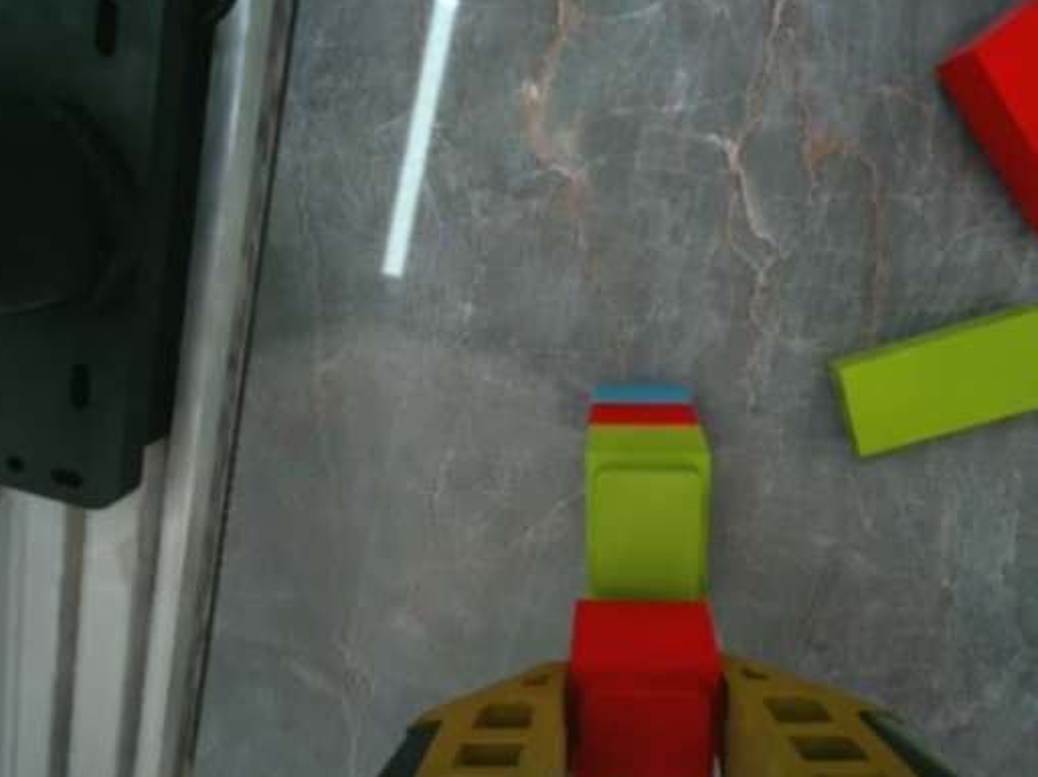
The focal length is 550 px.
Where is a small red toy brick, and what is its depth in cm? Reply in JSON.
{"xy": [670, 741], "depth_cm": 11.3}
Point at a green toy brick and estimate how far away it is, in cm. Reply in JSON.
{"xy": [644, 519], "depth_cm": 13.7}
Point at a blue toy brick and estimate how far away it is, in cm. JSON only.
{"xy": [612, 393], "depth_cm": 18.4}
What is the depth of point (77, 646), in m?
0.234
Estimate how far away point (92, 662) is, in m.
0.235
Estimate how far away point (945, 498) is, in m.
0.200
